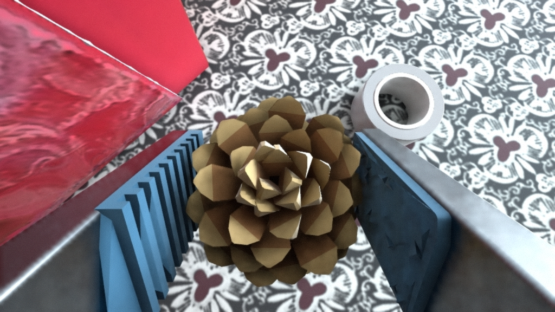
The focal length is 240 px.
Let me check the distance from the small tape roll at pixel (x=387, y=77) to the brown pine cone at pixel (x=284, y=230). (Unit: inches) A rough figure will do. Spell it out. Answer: Four inches
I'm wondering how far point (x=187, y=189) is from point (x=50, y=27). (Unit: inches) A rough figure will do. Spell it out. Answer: Two inches
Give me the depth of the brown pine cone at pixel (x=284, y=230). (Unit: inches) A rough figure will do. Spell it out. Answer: Two inches
